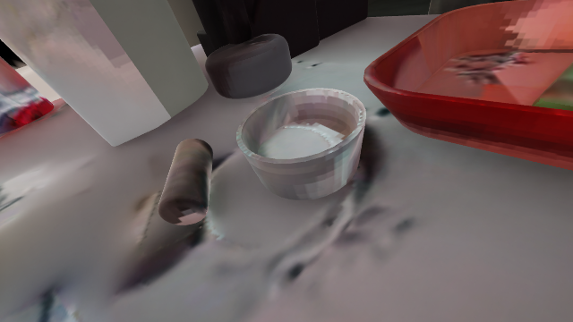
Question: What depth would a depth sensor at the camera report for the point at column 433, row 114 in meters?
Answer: ~0.070 m

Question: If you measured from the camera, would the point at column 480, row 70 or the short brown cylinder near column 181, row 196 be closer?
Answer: the short brown cylinder near column 181, row 196

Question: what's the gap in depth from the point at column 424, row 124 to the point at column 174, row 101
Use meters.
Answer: ~0.083 m

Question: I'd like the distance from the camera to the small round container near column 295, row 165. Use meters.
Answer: ~0.062 m

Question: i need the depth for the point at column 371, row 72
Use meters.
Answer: ~0.089 m

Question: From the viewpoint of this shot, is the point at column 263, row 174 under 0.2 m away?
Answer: yes

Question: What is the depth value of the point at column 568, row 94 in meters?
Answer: ~0.068 m

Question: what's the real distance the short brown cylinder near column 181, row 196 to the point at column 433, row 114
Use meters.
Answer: ~0.092 m

